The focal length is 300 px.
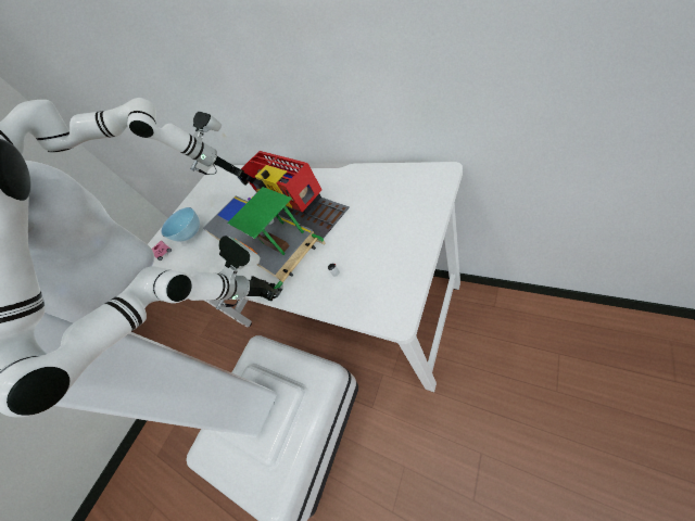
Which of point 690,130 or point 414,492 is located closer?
point 690,130

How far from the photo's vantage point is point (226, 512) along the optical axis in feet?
4.165

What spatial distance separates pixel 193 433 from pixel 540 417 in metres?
1.595

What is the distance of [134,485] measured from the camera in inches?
58.06

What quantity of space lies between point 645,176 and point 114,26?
1669 mm

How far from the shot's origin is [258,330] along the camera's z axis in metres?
1.749

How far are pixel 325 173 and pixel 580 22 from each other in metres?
0.786

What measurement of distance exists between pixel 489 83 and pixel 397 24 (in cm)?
25.6

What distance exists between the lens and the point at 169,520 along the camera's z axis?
1328mm

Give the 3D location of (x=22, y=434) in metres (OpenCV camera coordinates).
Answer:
(-1.341, 0.719, 1.221)

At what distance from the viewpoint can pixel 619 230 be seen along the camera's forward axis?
3.015 feet

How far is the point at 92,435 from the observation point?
1444 mm

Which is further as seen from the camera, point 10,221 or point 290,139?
point 290,139

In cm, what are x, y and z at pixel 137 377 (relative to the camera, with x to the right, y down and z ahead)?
(-46.1, 25.6, 64.9)

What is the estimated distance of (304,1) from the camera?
71.9 cm

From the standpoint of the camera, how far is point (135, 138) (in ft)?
5.102

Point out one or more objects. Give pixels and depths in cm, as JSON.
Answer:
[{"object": "blue bowl", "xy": [186, 224], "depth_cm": 122.8}]

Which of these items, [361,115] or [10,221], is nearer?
[10,221]
